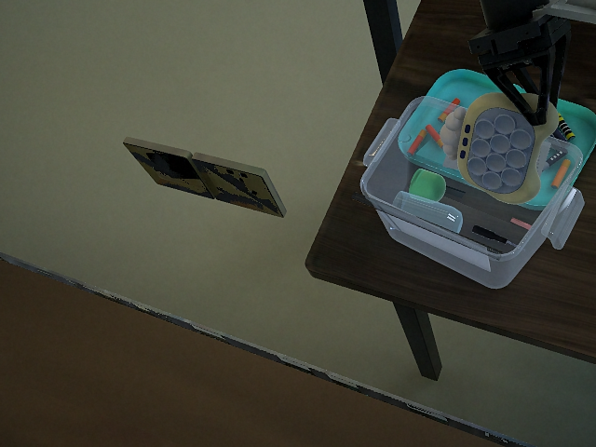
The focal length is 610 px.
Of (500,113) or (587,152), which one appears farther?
(587,152)

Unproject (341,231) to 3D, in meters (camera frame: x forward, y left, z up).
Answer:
(0.857, -0.061, -0.011)

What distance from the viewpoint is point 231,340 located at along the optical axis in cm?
156.0

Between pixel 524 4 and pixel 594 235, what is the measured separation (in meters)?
0.344

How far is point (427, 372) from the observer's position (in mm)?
1408

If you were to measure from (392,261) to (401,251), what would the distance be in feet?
0.059

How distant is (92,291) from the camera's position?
5.916 ft

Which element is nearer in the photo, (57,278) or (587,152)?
(587,152)

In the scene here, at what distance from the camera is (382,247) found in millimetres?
828

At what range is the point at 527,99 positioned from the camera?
1.941ft

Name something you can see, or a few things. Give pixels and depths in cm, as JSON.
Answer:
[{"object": "beige wall socket", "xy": [263, 194], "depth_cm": 63.9}, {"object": "black small screwdriver", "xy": [489, 236], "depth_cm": 78.1}, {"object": "green rounded cylinder", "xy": [425, 186], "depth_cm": 80.5}]

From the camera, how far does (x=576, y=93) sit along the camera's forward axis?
0.858m

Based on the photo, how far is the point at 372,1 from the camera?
43.25 inches

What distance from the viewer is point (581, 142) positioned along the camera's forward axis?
2.683ft

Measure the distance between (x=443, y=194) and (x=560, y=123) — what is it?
0.188 m

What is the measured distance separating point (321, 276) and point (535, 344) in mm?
282

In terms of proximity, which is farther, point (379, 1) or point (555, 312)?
point (379, 1)

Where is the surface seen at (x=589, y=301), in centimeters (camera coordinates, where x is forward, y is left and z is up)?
(72.1, -34.4, -9.2)
